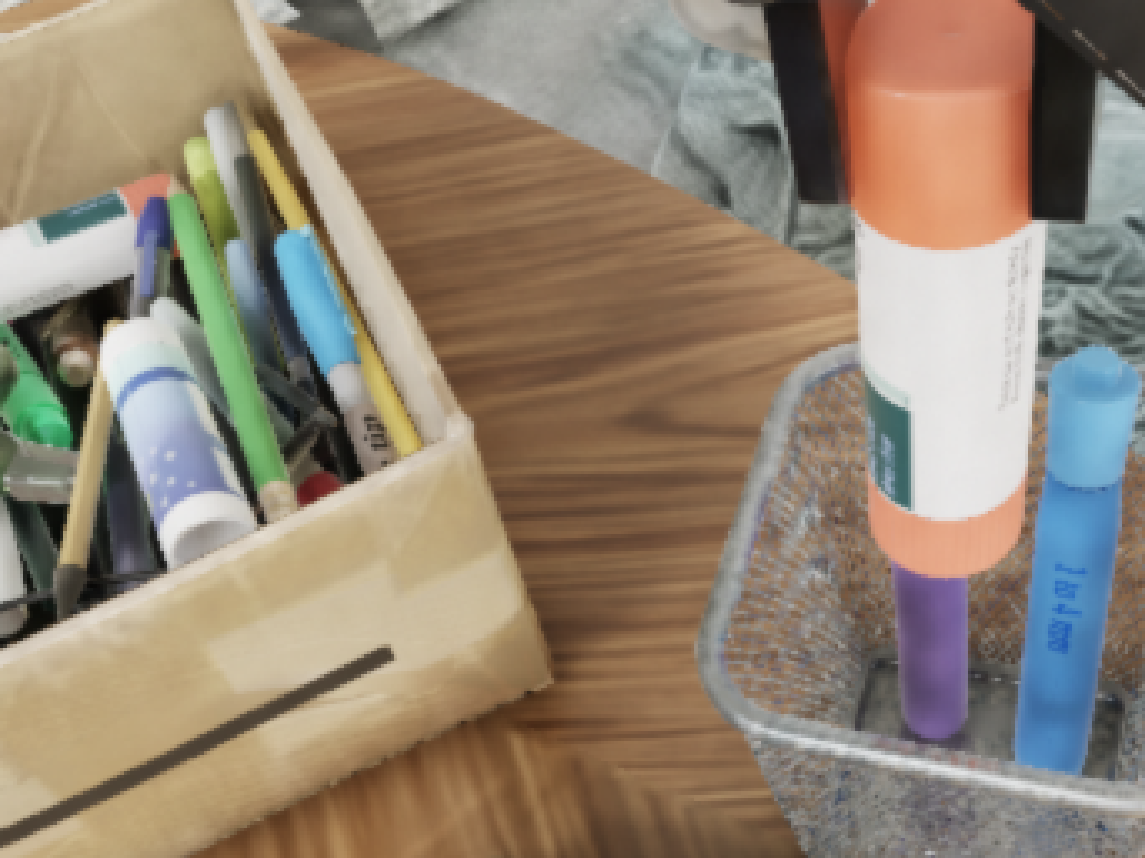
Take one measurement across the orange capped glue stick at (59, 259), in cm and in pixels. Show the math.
True span ≈ 2.6 cm
Edges: (43, 215), (73, 296)
Apparent span = √((73 - 43)² + (296 - 215)²) = 86 px
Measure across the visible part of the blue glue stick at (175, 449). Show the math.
True span ≈ 2.3 cm
Edges: (133, 463), (220, 435)
Apparent span = √((220 - 133)² + (463 - 435)²) = 91 px
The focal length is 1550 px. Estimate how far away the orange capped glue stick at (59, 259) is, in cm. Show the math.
Depth = focal length · true span / apparent span = 1550 · 2.6 / 86 = 46.9 cm
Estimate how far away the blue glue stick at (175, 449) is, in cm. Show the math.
Depth = focal length · true span / apparent span = 1550 · 2.3 / 91 = 39.2 cm
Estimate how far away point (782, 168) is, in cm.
113.1
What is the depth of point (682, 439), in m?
0.473
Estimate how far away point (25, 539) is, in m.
0.422
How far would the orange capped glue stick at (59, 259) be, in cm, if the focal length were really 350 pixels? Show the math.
Depth = focal length · true span / apparent span = 350 · 2.6 / 86 = 10.6 cm
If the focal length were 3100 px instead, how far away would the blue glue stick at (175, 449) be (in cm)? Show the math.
Depth = focal length · true span / apparent span = 3100 · 2.3 / 91 = 78.4 cm
